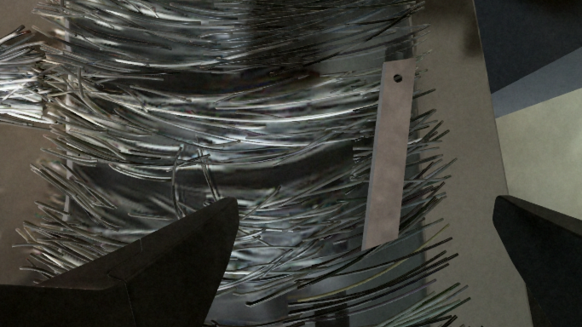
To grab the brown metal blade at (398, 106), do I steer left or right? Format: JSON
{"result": "right"}

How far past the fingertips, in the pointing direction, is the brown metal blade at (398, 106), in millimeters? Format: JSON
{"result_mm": 78}

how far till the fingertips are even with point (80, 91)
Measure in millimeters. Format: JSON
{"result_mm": 90}

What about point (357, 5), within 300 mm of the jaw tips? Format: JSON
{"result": true}

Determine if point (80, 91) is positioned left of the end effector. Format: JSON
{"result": true}

